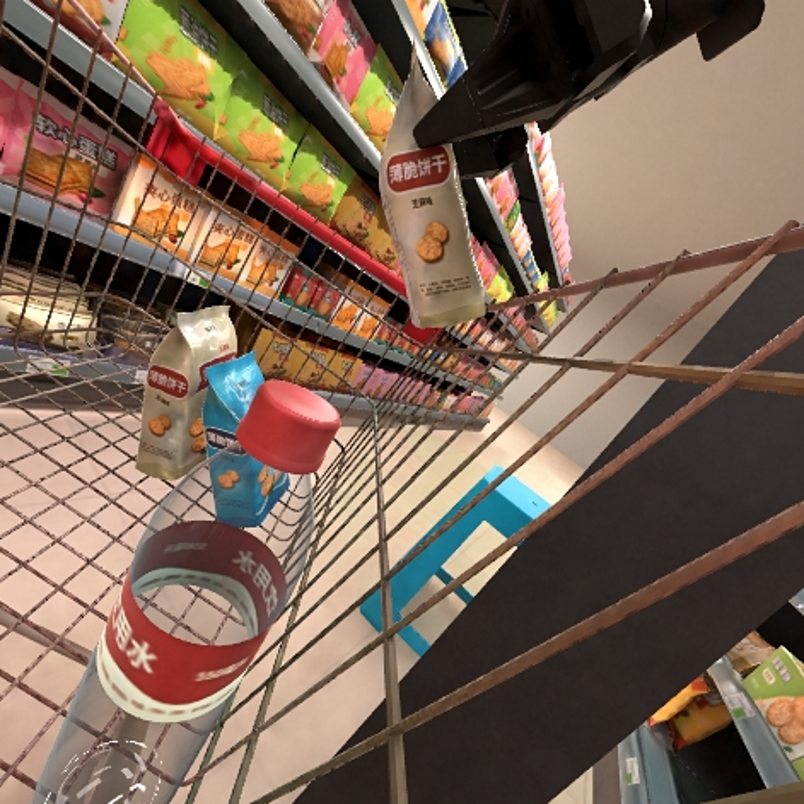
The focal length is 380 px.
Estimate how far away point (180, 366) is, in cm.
32.0
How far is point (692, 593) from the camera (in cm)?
27.6
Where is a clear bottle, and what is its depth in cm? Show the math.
Location: (118, 738)
Opposite edges: (102, 633), (231, 698)
Apparent size = sqrt((231 - 102)^2 + (698 - 633)^2) = 144 px
Real size ≈ 5.6 cm
Depth = focal length * real size / apparent size = 380 * 5.6 / 144 = 14.8 cm
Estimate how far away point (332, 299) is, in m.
1.573
